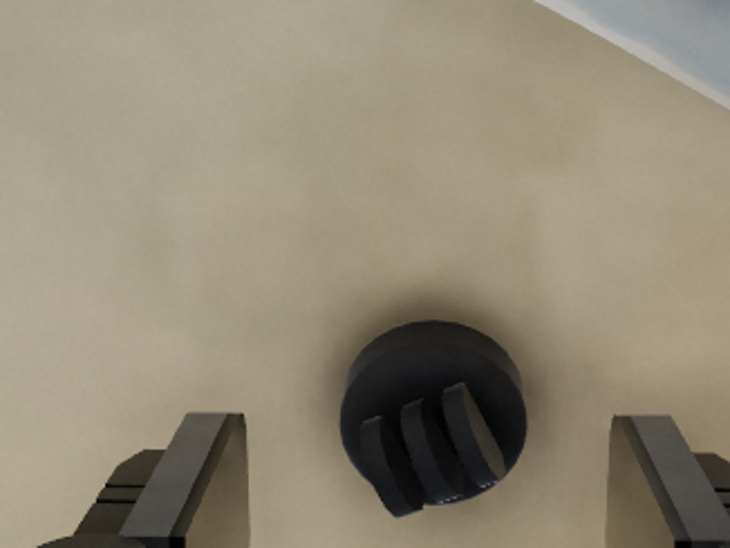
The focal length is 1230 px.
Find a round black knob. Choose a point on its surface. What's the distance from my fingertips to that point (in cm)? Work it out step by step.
Where the fingertips would meet: pixel (427, 499), depth ≈ 15.2 cm
Round black knob: pixel (428, 381), depth ≈ 16.8 cm
Ahead = object depth - fingertip depth = 16.8 - 15.2 = 1.6 cm
Right of the fingertips ≈ 0.1 cm
Down from the fingertips ≈ -1.3 cm
Straight-line distance = √(ahead² + right² + down²) = √(1.6² + 0.1² + (-1.3)²) = 2.1 cm
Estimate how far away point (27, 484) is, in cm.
19.1
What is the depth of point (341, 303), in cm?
17.5
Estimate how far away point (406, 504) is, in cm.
16.5
